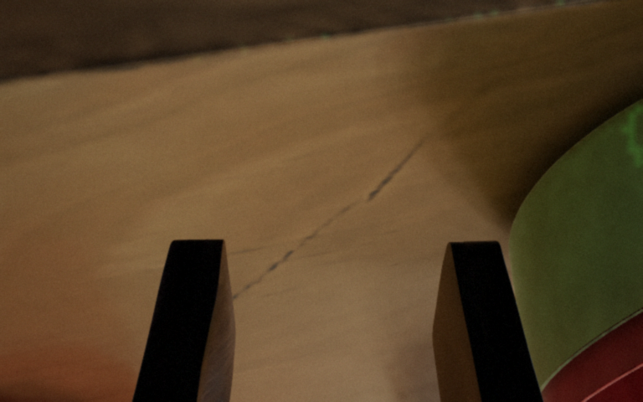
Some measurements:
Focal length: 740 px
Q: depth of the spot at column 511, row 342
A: 8.4 cm.
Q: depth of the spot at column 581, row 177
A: 16.2 cm.
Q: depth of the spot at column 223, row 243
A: 9.5 cm.
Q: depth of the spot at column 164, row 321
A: 8.7 cm.
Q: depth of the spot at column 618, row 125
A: 16.0 cm.
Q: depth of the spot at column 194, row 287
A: 9.0 cm.
